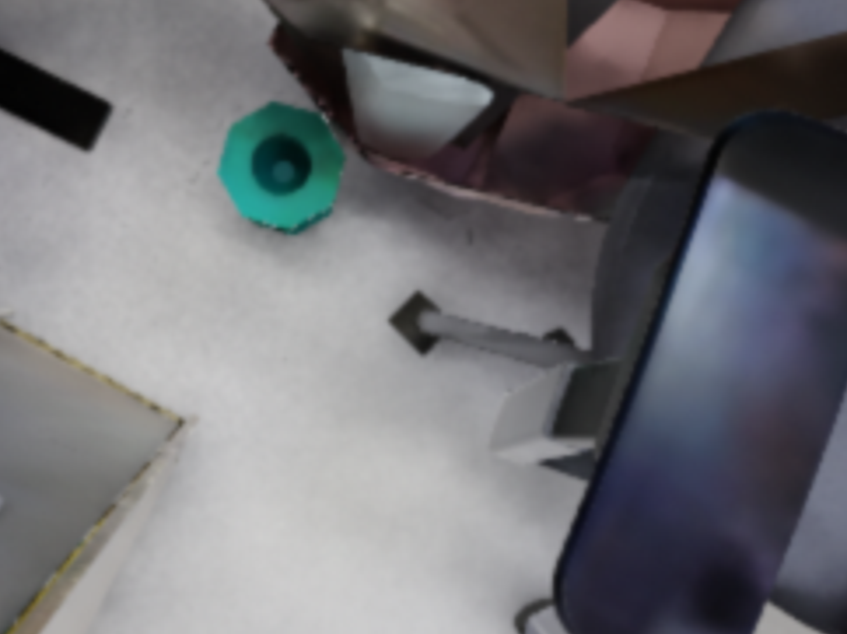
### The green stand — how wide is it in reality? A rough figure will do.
around 12 centimetres

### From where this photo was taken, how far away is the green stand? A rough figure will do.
around 102 centimetres

